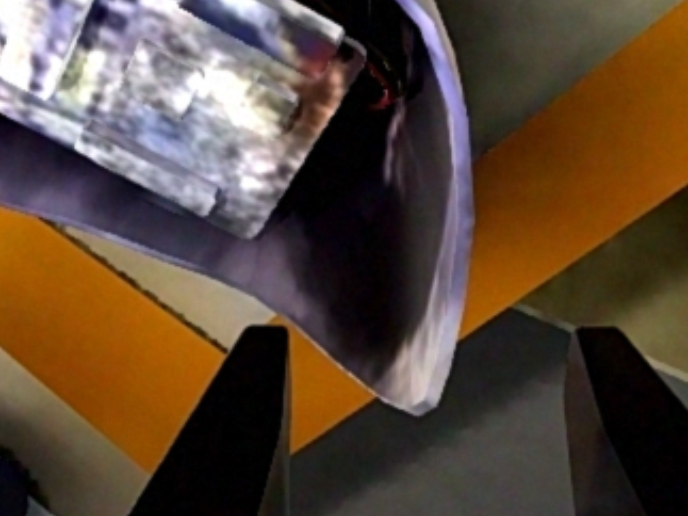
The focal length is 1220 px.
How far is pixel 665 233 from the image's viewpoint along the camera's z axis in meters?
0.875

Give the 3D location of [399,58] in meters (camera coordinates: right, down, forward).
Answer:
(0.008, -0.029, 0.178)

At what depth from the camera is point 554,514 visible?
1.482 meters

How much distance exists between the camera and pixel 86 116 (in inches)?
7.00

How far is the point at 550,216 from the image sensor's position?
0.199m

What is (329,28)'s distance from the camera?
6.13 inches

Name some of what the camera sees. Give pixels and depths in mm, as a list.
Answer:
- circuit board [167,75]: 168 mm

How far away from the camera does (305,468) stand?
1643mm

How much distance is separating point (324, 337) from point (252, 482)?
3.61 inches

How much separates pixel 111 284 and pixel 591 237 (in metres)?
0.110

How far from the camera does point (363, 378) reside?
0.178 m

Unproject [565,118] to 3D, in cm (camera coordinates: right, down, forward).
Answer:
(3.4, -2.1, 18.6)

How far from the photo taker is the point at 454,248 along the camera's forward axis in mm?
139

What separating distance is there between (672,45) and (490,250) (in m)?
0.053

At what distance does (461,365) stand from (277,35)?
1249mm
